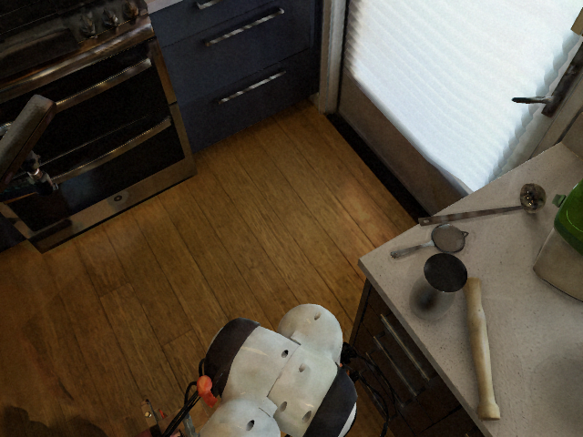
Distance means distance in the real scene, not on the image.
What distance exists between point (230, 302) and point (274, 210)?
1.530 ft

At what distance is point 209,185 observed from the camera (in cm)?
233.7

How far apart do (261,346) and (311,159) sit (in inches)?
70.73

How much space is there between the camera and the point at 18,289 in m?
2.092

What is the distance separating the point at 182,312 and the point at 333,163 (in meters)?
0.973

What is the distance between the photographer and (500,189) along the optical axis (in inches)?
47.61

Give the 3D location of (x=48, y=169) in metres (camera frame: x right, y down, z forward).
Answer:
(-0.865, -0.174, 1.797)

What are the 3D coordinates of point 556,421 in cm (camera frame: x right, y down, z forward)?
(49.7, 38.0, 94.7)

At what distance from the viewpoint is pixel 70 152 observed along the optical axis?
5.892 feet

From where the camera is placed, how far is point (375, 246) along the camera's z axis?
2.161m

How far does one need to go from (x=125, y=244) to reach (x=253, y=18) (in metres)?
1.081

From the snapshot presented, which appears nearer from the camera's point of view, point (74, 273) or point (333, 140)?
point (74, 273)

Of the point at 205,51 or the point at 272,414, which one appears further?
the point at 205,51

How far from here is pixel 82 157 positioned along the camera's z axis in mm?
1845

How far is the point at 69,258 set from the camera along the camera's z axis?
2160 mm

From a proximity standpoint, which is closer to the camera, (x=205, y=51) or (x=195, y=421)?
(x=195, y=421)

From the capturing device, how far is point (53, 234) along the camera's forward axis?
2.059 m

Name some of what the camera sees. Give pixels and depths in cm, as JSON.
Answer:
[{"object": "drawer", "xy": [268, 96], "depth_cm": 228.8}, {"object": "small mesh strainer", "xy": [452, 244], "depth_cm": 111.8}, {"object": "metal ladle", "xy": [531, 201], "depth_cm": 118.3}, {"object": "oven door", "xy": [152, 160], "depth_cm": 206.8}, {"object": "silver cup", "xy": [428, 293], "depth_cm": 95.6}, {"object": "wooden rolling pin", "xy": [474, 290], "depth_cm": 103.9}]
